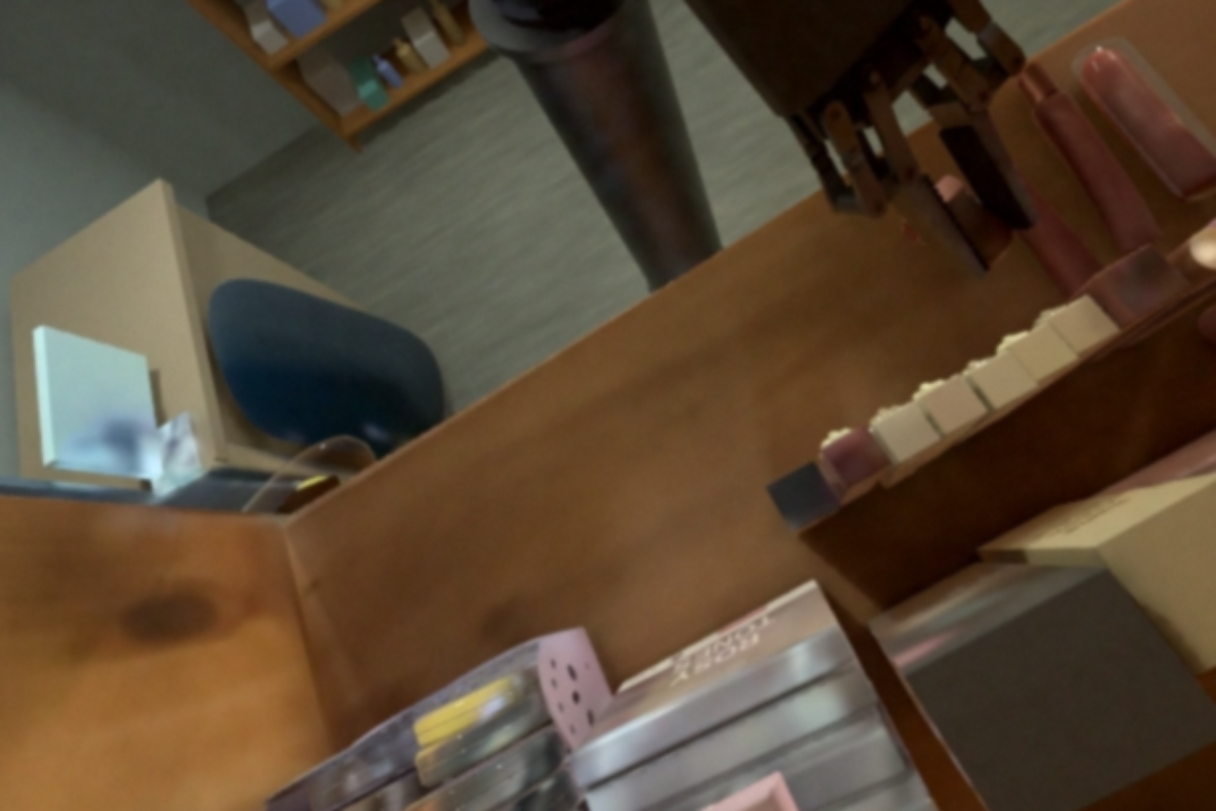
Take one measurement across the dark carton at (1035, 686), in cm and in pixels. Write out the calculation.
True size ≈ 6.4 cm
Opposite edges: (941, 743), (1148, 619)
Size in pixels = √((1148 − 941)² + (743 − 619)²) = 241 px
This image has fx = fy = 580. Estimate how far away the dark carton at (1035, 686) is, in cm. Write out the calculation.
Depth = focal length × true size / size in pixels = 580 × 6.4 / 241 = 15.4 cm
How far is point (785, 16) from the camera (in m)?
0.215
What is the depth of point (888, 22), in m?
0.226
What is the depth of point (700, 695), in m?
0.231
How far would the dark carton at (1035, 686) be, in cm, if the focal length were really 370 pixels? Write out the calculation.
Depth = focal length × true size / size in pixels = 370 × 6.4 / 241 = 9.8 cm
